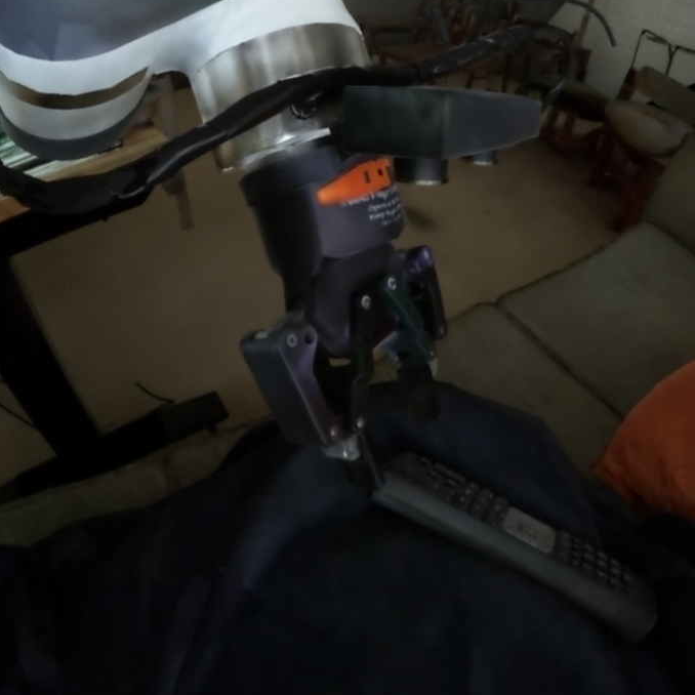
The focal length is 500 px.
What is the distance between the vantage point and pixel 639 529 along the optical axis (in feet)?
0.97

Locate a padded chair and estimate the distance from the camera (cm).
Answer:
(646, 122), 151.6 cm

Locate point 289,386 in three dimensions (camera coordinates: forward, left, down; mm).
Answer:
(206, 24, 17)

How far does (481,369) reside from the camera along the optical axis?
2.233 feet

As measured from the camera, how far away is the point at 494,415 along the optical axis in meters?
0.38

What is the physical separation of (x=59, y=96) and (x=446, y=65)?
0.17 meters

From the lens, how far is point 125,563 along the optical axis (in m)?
0.33

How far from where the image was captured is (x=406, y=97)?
13.6cm

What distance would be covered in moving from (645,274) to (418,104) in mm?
856

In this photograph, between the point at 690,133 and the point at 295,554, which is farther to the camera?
the point at 690,133

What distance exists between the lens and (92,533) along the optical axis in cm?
45.6

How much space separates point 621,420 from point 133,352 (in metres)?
1.17

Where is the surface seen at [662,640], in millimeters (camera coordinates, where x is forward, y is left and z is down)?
(204, -175, 163)

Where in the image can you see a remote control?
[623,602]

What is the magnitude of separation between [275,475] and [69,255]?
163.2 centimetres

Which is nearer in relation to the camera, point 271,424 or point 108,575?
point 108,575

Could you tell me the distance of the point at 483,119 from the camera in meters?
0.16

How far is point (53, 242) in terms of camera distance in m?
1.62

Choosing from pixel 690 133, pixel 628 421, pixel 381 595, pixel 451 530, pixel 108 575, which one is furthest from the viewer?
pixel 690 133
